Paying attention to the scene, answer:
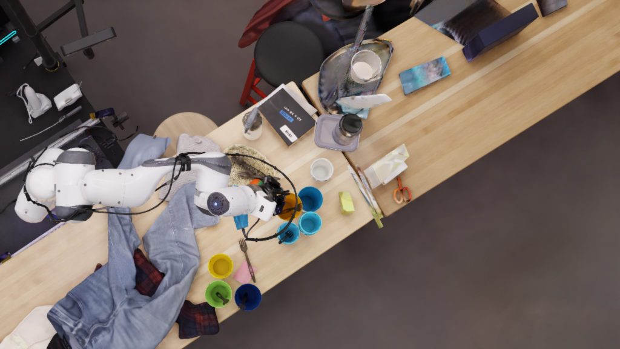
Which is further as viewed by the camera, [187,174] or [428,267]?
[428,267]

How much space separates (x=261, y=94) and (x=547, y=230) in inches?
62.69

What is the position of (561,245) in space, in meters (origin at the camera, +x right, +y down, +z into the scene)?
(1.258, 0.356, 3.924)

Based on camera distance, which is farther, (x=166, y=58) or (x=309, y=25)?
(x=166, y=58)

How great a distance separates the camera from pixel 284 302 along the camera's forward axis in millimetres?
3774

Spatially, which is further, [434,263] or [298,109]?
[434,263]

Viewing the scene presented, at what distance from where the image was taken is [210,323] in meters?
2.746

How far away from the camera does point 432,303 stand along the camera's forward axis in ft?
12.569

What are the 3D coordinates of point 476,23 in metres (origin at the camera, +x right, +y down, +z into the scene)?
(0.646, -0.585, 3.037)

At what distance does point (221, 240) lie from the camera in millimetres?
2828

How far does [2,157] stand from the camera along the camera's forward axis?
291.0 cm

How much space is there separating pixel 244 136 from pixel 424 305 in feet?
4.778

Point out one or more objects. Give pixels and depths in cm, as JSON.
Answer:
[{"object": "blue jeans", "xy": [92, 302], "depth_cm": 261.6}, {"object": "black box", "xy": [286, 109], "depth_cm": 286.9}, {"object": "blue rectangular slab", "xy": [418, 75], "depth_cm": 296.7}, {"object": "dark red plaid cloth", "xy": [192, 314], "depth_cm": 274.7}, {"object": "dark water bottle", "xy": [342, 137], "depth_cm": 272.5}]

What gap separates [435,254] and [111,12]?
6.578 ft

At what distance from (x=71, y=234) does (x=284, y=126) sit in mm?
850

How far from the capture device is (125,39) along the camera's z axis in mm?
3889

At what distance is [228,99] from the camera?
3890mm

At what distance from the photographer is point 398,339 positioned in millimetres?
3794
